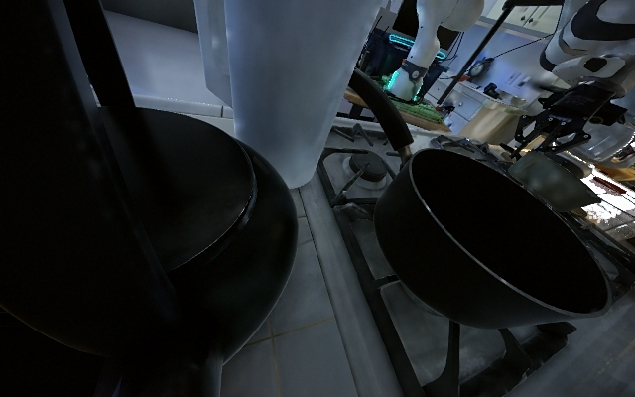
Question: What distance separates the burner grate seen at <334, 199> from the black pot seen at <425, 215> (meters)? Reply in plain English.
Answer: Roughly 0.138 m in a straight line.

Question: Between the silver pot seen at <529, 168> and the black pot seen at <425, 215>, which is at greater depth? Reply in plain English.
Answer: The silver pot is further.

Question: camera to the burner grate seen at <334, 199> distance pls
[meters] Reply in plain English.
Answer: That's 0.274 m.

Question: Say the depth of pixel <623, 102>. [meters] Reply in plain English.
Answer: It's 0.587 m away.

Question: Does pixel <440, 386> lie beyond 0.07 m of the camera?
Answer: Yes.

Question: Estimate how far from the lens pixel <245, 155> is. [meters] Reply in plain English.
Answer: Roughly 0.128 m from the viewpoint.

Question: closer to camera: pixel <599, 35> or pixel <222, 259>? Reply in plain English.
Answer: pixel <222, 259>

